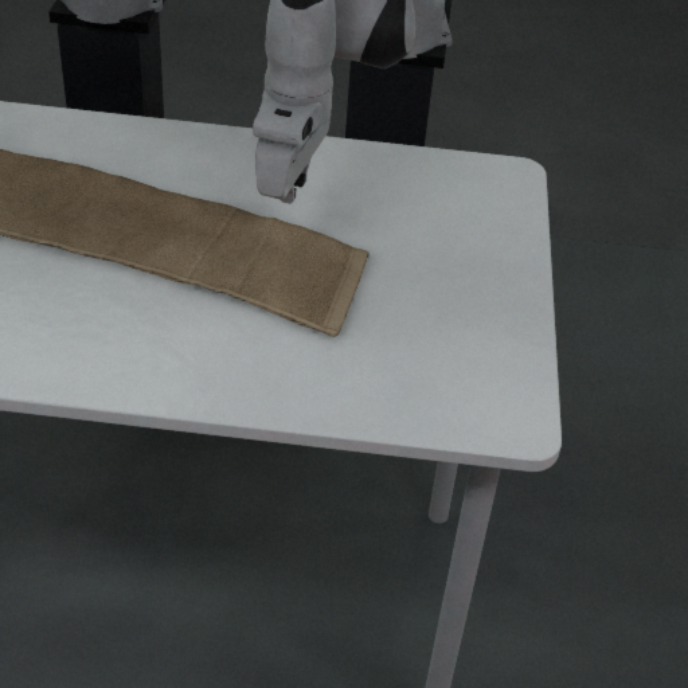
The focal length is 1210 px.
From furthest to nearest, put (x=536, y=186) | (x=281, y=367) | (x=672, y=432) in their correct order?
1. (x=672, y=432)
2. (x=536, y=186)
3. (x=281, y=367)

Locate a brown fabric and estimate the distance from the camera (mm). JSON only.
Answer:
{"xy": [176, 241], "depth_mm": 1628}

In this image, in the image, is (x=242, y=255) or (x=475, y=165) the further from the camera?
(x=475, y=165)

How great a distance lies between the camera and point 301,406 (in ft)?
4.709

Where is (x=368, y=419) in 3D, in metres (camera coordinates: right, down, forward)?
(0.029, 0.090, 1.426)

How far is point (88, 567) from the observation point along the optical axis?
2.202m

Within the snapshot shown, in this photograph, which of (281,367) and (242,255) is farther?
(242,255)

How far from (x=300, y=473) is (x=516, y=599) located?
0.496 metres

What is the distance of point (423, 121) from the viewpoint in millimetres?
2077

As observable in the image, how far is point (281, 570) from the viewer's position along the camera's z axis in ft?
7.301

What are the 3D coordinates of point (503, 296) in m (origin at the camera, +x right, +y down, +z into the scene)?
(0.211, -0.063, 1.601)

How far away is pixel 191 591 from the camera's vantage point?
7.141 ft

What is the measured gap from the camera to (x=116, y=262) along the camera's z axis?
5.261ft

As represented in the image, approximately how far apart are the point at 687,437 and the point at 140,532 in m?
1.156

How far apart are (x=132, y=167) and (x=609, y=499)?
1.203m

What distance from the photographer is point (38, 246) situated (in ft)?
5.308

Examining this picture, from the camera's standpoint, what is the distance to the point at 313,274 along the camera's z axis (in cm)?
159.7

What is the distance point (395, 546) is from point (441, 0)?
3.269 ft
